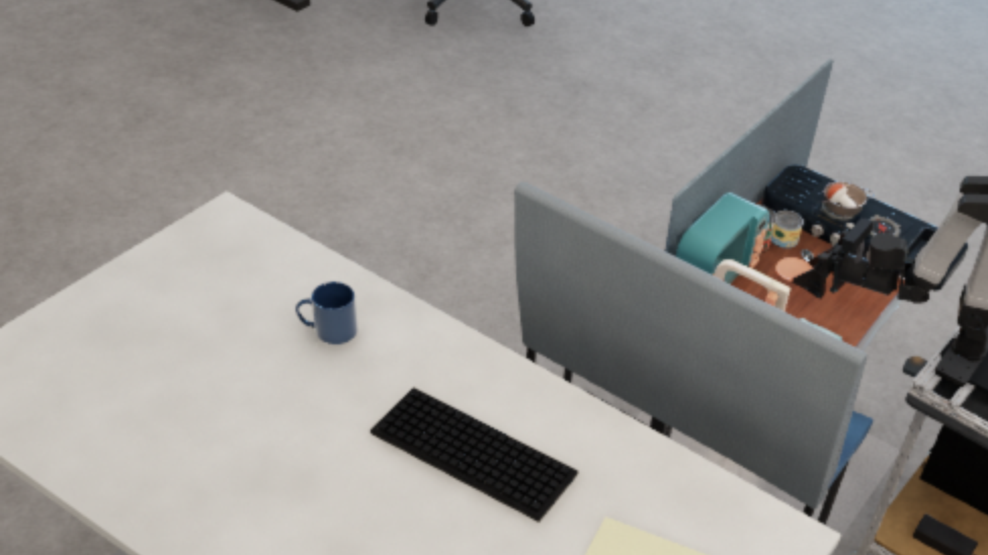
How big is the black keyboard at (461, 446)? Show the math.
Real size ≈ 35.5 cm
Edges: (391, 411), (560, 497)
Apparent size = sqrt((560 - 391)^2 + (497 - 411)^2) = 190 px
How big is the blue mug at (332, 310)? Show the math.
Real size ≈ 11.1 cm
Edges: (313, 291), (356, 334)
Apparent size = sqrt((356 - 313)^2 + (334 - 291)^2) = 61 px
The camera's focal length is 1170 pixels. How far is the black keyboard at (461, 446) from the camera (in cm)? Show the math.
Distance = focal length * real size / apparent size = 1170 * 35.5 / 190 = 218.6 cm
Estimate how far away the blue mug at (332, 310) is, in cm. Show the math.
Distance = focal length * real size / apparent size = 1170 * 11.1 / 61 = 212.9 cm
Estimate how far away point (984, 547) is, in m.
2.789
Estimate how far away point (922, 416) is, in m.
2.436
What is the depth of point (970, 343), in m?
2.394
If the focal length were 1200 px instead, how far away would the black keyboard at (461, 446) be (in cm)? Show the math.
Distance = focal length * real size / apparent size = 1200 * 35.5 / 190 = 224.2 cm
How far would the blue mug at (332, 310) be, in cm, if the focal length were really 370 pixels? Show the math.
Distance = focal length * real size / apparent size = 370 * 11.1 / 61 = 67.3 cm
